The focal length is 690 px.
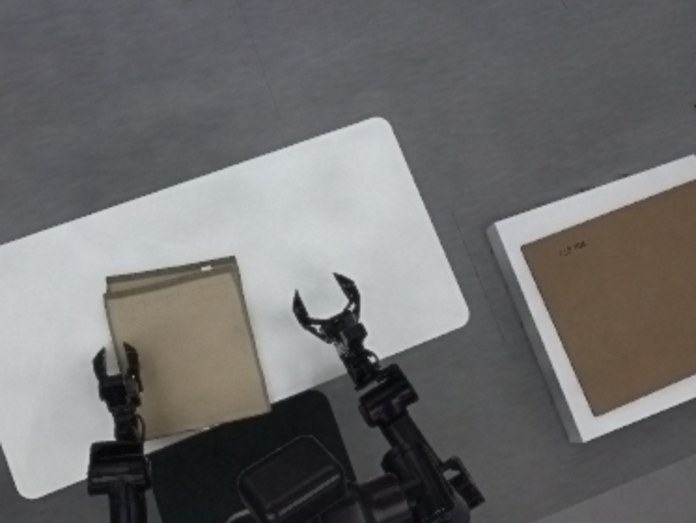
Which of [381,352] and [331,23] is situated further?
[331,23]

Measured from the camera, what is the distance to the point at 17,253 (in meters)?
1.634

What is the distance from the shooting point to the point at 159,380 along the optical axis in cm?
162.8

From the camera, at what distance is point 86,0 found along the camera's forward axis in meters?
2.662

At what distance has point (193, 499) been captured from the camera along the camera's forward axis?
2.021 metres

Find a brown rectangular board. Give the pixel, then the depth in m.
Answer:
[637, 275], 2.717 m

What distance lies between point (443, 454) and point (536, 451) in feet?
1.169

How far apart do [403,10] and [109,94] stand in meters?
1.215

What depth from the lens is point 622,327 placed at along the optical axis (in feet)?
8.716

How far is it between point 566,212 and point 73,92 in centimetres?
190.1

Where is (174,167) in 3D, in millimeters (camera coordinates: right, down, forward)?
(-649, -349, 2577)

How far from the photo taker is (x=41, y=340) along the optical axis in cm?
160.0

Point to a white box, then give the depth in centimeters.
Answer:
(573,400), 256.5 centimeters

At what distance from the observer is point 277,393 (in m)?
1.687

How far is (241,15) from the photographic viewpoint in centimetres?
276.9

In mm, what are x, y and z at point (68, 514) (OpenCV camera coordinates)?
(-951, 859, 2225)

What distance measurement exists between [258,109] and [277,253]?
1095 mm

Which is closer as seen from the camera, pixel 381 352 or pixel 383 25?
pixel 381 352

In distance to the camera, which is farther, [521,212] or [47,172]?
[521,212]
